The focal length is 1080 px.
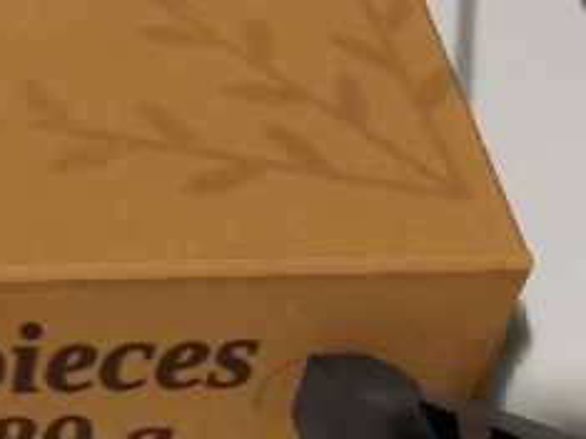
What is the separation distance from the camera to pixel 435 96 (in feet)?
0.42

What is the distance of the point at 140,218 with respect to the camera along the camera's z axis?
4.26 inches

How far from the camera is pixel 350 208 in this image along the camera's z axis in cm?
11.3

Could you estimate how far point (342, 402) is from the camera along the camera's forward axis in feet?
0.36

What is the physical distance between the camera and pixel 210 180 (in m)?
0.11

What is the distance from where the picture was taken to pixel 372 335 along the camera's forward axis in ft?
0.39

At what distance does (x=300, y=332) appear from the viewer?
0.12 metres

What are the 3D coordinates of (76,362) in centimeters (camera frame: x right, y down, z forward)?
(-2.3, 1.5, 11.3)

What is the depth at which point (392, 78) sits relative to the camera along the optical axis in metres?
0.13

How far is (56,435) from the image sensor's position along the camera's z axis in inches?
4.87

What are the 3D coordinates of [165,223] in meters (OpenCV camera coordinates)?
(-0.013, 0.000, 0.108)

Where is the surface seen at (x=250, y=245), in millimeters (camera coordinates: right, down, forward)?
(-4, 3, 108)

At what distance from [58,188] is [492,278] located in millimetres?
45
